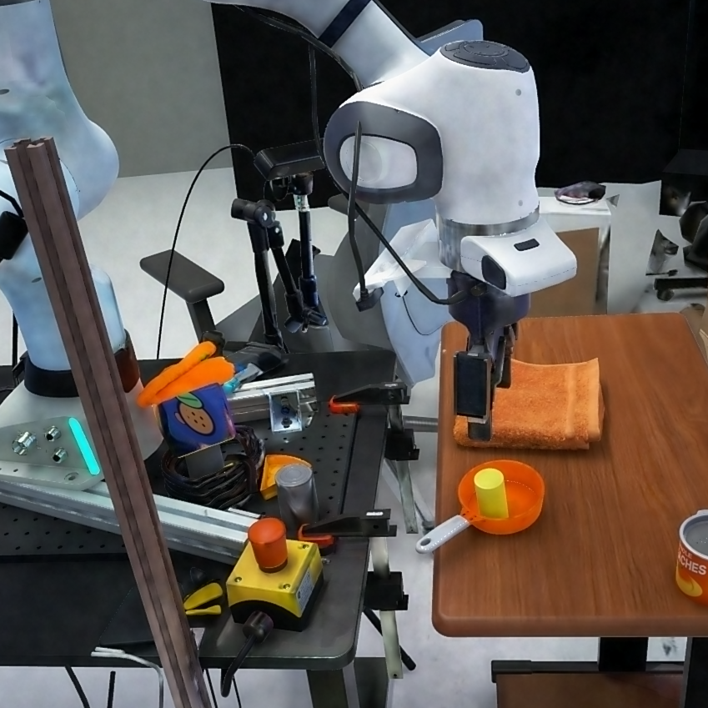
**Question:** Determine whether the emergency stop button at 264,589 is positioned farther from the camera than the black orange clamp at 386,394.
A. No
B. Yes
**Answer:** A. No

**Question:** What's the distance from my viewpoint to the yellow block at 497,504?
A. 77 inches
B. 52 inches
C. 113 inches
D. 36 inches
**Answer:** D. 36 inches

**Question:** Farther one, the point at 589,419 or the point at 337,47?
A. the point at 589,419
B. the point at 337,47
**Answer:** A. the point at 589,419

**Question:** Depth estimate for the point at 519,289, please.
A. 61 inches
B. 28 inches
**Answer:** B. 28 inches

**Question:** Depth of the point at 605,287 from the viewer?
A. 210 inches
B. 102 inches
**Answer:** B. 102 inches

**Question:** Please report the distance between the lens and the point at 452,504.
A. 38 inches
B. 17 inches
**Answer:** A. 38 inches

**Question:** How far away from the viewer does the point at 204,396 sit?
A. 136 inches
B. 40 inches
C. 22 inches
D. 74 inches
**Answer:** B. 40 inches

